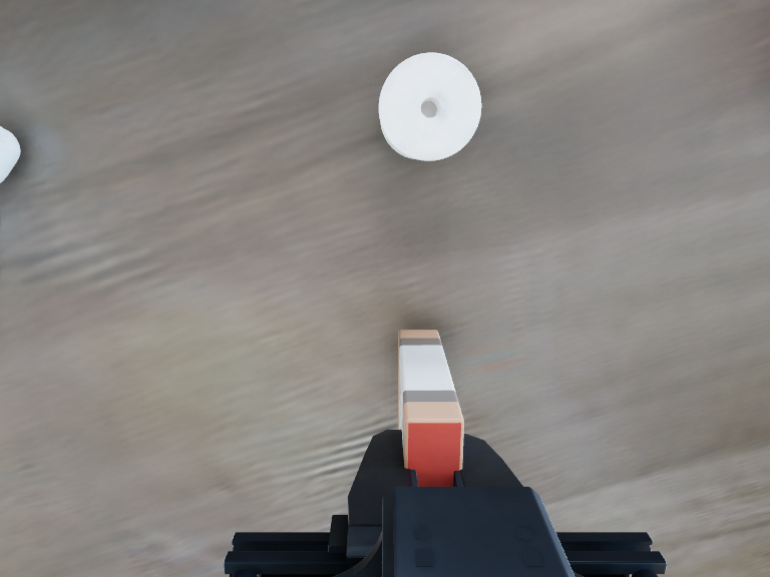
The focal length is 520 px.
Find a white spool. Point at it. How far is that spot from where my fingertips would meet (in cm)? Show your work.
Where the fingertips would meet: pixel (425, 459), depth: about 16.5 cm
White spool: pixel (425, 116), depth: about 15.0 cm
Forward = object depth - fingertip depth = 15.0 - 16.5 = -1.5 cm
Right of the fingertips: about -0.1 cm
Down from the fingertips: about -10.4 cm
Distance = sqrt(forward^2 + right^2 + down^2) = sqrt((-1.5)^2 + (-0.1)^2 + (-10.4)^2) = 10.5 cm
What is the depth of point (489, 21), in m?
0.186
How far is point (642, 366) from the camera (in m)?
0.220
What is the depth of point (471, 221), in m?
0.205
